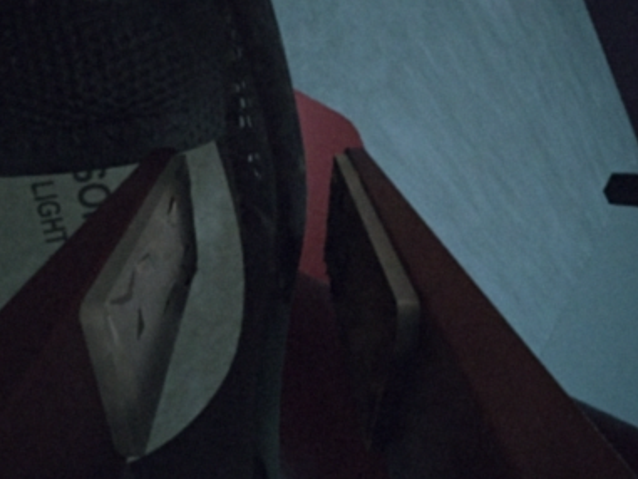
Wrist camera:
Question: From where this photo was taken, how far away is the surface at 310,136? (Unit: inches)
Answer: 21.6 in.

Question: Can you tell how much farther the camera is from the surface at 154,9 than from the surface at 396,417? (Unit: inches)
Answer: 0.8 in.

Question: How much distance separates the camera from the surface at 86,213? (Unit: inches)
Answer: 3.8 in.

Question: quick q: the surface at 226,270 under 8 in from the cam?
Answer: Yep.

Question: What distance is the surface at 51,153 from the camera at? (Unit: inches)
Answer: 2.3 in.

